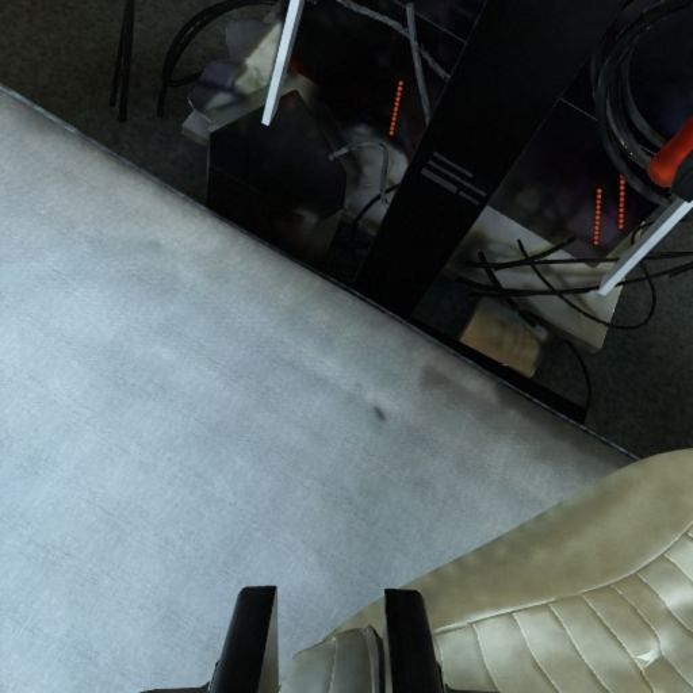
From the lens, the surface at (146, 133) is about 44 inches away.
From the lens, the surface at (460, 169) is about 25 inches away.
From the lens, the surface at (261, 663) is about 4 inches away.
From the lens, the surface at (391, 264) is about 32 inches away.
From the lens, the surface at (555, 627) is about 7 inches away.
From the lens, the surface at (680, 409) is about 44 inches away.
